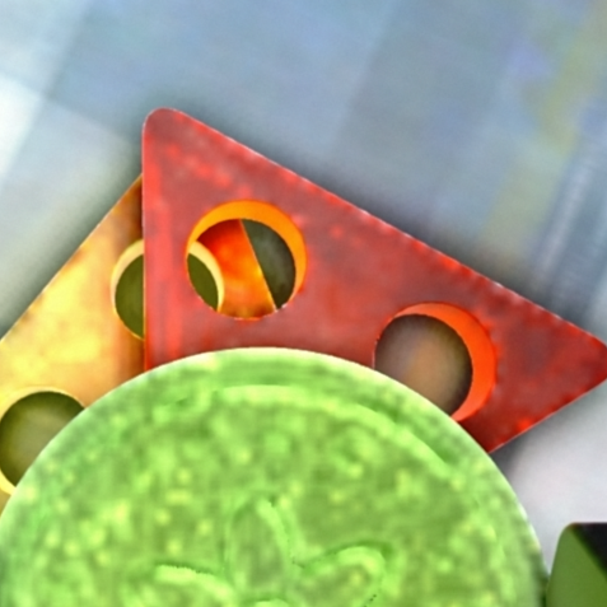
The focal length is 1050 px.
* **jaw tips to the red triangle @ <328, 314> forward along the approach axis:** 32 millimeters.
* **shift to point the fingers at the red triangle @ <328, 314>:** 10 millimeters to the right, then 6 millimeters up.
